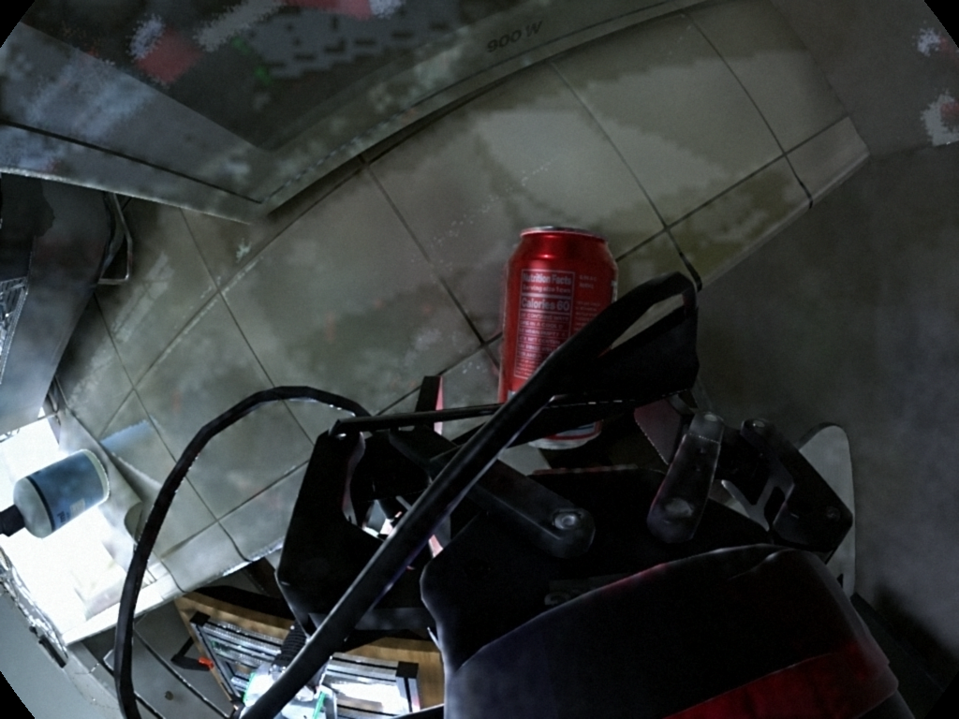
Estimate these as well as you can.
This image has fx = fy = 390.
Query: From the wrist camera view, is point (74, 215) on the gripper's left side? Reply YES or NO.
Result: YES
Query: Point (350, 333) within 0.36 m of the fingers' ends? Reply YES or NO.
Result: YES
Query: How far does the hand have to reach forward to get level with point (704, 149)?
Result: 12.2 cm
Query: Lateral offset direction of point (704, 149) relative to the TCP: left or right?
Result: right
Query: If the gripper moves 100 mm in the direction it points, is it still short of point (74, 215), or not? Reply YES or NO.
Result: NO
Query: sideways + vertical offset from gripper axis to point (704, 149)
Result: right by 15.0 cm and up by 13.5 cm
